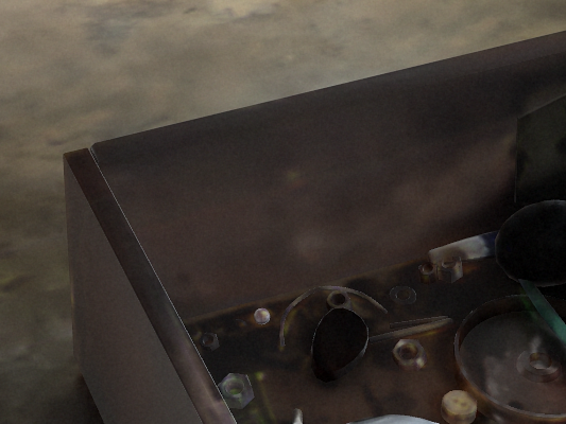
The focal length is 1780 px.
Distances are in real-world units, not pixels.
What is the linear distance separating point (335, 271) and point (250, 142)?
0.079 m

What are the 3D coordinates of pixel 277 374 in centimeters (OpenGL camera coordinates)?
(-0.2, -5.7, -62.6)

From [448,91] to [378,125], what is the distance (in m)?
0.028

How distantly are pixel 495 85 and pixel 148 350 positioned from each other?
0.173 m

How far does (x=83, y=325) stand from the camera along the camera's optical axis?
2.044 ft

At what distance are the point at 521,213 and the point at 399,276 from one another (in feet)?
0.168

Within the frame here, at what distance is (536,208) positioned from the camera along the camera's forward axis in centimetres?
65.6

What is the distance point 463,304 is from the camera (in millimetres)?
656

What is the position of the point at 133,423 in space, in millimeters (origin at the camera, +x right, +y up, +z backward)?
(-49, -69, -582)

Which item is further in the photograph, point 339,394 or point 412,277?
point 412,277

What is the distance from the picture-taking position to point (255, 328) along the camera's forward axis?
64.3cm

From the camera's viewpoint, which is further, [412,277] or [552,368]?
[412,277]

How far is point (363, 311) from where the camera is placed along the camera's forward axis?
2.137 ft

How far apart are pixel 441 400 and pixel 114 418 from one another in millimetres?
113

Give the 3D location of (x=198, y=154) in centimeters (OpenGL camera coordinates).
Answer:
(-2.8, 1.9, -59.8)

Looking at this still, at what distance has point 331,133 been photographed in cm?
61.6

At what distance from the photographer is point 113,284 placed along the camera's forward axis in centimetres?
56.4

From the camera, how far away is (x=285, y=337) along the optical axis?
0.640 metres

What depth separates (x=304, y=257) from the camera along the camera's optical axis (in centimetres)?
64.9

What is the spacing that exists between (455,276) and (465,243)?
1.3 centimetres
